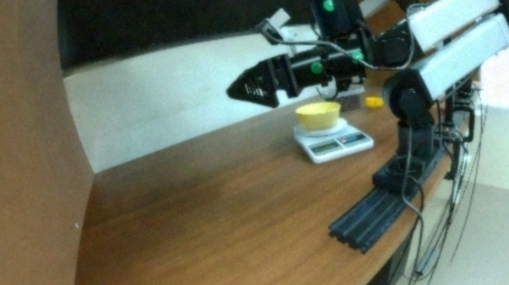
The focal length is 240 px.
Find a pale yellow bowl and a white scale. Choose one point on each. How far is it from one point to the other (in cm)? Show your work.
Pale yellow bowl: at (324, 121), depth: about 57.6 cm
White scale: at (331, 141), depth: about 55.0 cm
Gap across the image: about 5.0 cm
Depth gap = 57.6 - 55.0 = 2.6 cm
Total distance = sqrt(gap across the image^2 + depth gap^2) = sqrt(5.0^2 + 2.6^2) = 5.6 cm
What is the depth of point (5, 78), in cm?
21.8
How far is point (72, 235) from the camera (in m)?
0.318
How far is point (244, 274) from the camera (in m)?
0.253
